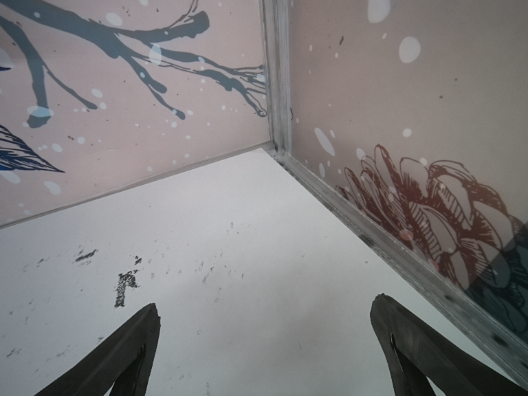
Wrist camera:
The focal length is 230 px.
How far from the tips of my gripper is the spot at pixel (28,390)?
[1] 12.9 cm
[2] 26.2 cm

[2] 26.2 cm

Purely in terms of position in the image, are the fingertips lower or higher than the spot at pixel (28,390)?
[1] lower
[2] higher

[2] higher

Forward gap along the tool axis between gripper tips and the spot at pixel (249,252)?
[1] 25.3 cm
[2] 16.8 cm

[2] 16.8 cm

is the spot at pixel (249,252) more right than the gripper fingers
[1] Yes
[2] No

[2] No

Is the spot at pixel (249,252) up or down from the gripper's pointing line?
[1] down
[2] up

[1] down

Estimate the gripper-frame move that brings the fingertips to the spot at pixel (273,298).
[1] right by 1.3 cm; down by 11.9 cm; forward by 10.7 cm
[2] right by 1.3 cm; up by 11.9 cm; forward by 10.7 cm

[1] right by 1.3 cm; down by 11.9 cm; forward by 10.7 cm

